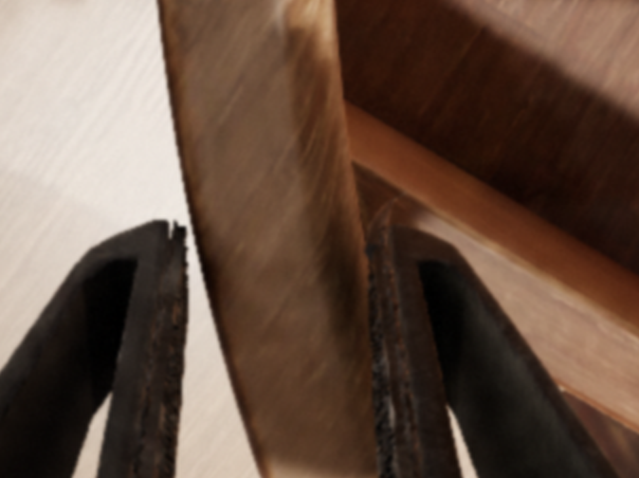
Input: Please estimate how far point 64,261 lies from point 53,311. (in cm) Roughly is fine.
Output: 63 centimetres
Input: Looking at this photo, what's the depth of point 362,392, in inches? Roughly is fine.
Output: 5 inches
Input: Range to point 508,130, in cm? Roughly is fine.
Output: 23 centimetres
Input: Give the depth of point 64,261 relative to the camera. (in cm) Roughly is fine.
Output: 72 centimetres
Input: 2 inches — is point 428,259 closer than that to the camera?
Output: Nope
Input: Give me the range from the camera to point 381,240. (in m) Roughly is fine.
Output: 0.12 metres
